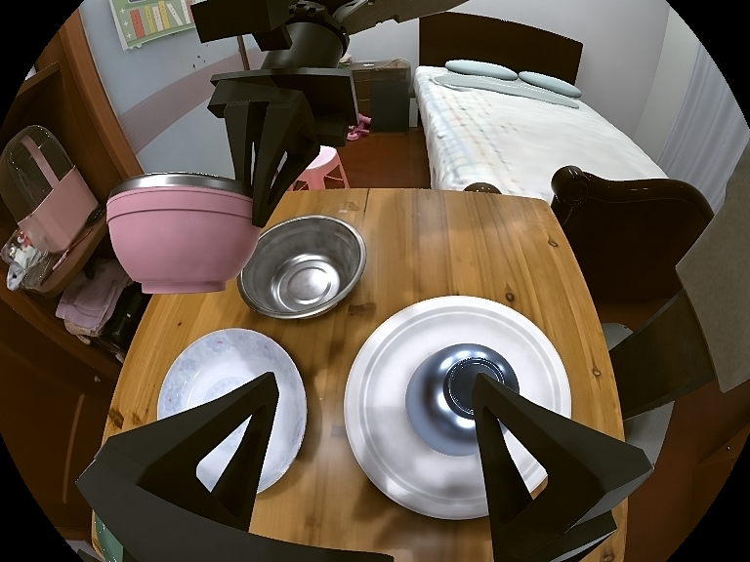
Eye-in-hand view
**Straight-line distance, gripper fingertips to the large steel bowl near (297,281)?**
0.264 m

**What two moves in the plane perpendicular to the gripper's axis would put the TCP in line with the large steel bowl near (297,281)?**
left by 0.108 m / down by 0.050 m

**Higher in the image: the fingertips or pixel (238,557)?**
the fingertips

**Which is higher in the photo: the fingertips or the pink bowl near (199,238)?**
the pink bowl near (199,238)

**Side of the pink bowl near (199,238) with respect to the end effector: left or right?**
left

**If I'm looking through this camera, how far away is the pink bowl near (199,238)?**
0.133 m

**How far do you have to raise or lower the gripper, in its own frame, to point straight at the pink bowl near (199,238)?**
up by 0.054 m

